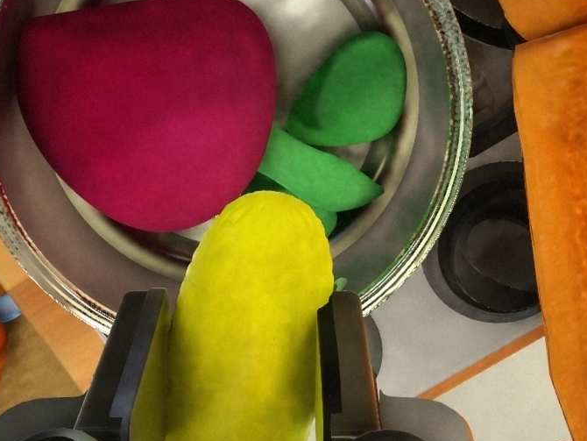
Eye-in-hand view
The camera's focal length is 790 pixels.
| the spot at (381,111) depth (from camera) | 241 mm |
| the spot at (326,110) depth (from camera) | 240 mm |
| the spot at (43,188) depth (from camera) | 232 mm |
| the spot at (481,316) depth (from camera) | 292 mm |
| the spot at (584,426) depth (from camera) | 221 mm |
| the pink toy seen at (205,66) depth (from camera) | 217 mm |
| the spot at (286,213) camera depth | 121 mm |
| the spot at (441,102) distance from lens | 212 mm |
